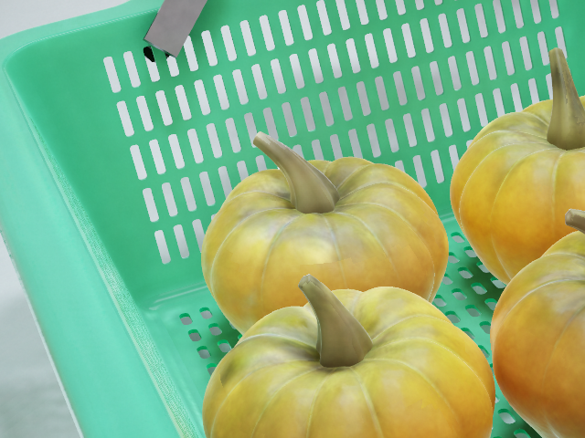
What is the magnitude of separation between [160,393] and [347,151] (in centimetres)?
23.8

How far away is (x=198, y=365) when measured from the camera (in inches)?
22.17

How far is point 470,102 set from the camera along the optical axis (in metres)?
0.618

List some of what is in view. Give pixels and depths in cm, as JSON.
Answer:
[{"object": "green plastic basket", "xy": [95, 302], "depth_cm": 41.6}]

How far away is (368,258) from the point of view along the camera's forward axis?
521 mm

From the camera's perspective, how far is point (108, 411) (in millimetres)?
375

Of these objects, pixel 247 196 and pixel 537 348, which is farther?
pixel 247 196

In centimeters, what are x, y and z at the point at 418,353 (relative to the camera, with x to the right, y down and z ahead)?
(3.3, 3.5, 45.6)

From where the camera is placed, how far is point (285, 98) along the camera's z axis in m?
0.599

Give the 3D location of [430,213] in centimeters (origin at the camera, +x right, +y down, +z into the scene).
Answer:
(4.3, -0.2, 54.3)

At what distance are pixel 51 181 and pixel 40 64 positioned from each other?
0.105 meters

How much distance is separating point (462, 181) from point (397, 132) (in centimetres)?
5.9

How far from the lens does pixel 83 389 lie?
384mm

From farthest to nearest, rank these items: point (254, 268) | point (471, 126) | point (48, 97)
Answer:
1. point (471, 126)
2. point (48, 97)
3. point (254, 268)

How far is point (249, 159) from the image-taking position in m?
0.600

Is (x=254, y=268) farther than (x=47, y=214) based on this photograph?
Yes

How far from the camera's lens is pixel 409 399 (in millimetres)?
444

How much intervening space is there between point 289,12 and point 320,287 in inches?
6.36
